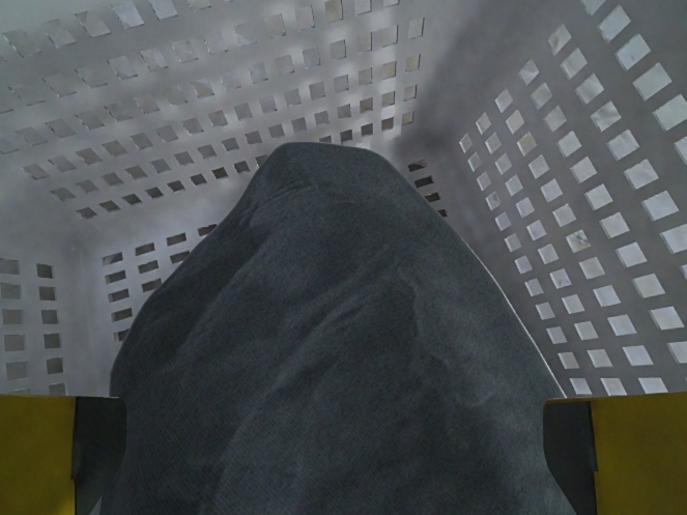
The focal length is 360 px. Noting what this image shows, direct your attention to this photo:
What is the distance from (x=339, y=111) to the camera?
0.660 ft

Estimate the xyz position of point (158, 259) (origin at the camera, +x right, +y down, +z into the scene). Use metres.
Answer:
(-0.090, 0.001, 0.174)

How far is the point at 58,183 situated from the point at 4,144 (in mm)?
95

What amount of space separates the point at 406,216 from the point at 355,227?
2.1cm

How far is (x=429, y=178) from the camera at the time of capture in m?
0.190

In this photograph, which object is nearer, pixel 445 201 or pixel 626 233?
pixel 626 233

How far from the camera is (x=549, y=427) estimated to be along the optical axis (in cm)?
7.9

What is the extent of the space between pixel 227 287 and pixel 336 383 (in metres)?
0.048

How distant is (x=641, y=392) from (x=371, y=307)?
96 millimetres

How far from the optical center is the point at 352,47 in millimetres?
135

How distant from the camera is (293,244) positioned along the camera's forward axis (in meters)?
0.121

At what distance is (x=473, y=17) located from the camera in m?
0.136

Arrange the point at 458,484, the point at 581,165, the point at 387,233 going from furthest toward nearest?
1. the point at 581,165
2. the point at 387,233
3. the point at 458,484

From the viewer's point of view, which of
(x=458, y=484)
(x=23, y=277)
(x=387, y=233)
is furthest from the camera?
(x=23, y=277)

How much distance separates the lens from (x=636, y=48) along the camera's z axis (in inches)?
8.24

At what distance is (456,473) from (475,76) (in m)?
0.148

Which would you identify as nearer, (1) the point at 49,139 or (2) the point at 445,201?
(1) the point at 49,139

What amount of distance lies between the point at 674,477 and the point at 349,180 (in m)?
0.108

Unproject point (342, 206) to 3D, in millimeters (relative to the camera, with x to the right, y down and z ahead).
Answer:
(0, -18, 124)

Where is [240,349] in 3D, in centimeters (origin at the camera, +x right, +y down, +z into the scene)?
(-3.2, 2.9, 11.2)

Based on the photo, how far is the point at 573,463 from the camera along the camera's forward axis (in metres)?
0.072

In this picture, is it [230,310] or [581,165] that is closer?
[230,310]

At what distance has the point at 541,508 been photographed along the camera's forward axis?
0.101 m
